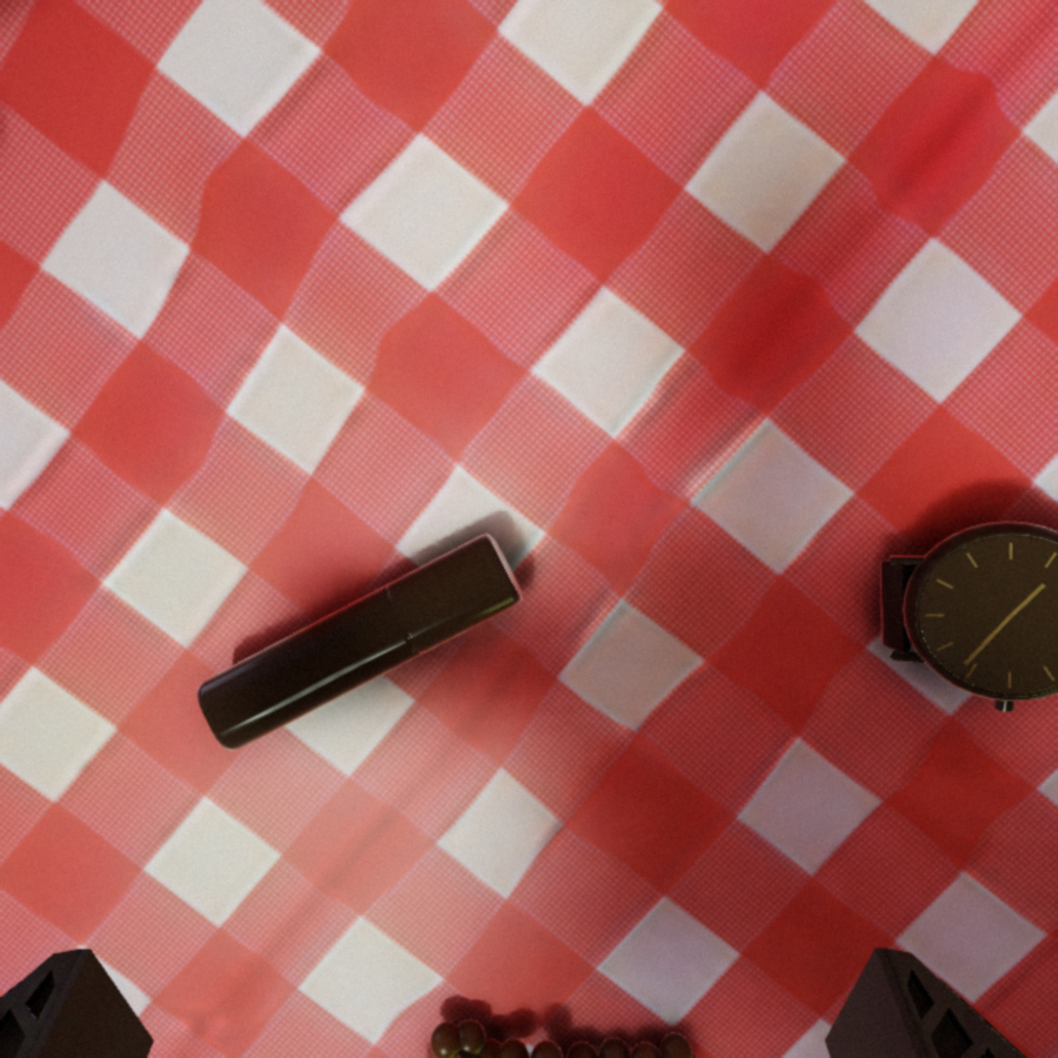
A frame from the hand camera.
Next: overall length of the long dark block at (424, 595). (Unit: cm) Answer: Around 2.7 centimeters
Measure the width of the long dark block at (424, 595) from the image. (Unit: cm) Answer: Around 1.7 centimeters
